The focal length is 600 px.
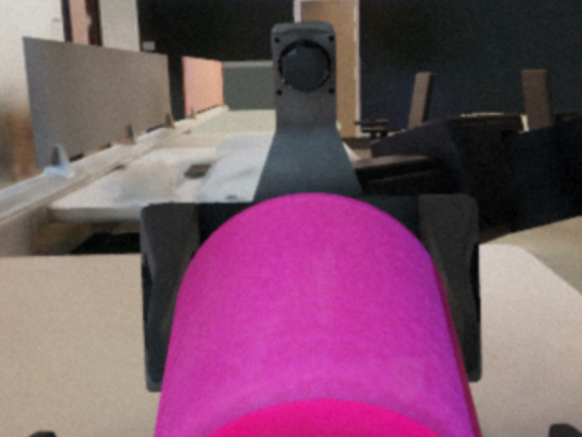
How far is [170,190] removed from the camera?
1.41 meters

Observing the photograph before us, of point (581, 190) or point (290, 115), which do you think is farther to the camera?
point (581, 190)

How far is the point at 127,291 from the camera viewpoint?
81.6 centimetres

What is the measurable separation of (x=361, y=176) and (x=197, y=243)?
19.1 centimetres

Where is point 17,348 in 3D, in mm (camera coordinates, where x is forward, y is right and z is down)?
(660, -292, 138)

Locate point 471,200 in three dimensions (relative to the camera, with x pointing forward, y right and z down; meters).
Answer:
(0.208, 0.063, -0.007)

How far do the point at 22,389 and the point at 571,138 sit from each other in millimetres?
546

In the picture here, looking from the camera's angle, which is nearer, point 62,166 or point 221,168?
point 62,166

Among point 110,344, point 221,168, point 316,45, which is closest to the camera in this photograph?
point 316,45

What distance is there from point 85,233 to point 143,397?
1.12 m

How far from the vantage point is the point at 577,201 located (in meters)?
0.52

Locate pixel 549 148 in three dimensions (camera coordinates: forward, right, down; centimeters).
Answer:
(52.5, 23.1, -6.3)

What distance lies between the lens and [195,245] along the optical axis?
8.23 inches

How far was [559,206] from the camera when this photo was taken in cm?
52.3

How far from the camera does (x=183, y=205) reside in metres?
0.21

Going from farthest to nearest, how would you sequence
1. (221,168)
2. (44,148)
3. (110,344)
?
(221,168)
(44,148)
(110,344)

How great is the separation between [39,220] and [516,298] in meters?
1.01

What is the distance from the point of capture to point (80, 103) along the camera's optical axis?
5.542 ft

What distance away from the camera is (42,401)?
552 millimetres

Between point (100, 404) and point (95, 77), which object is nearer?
point (100, 404)

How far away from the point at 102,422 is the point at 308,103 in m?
0.39

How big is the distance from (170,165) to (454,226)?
5.426 ft

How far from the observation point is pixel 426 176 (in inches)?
16.77
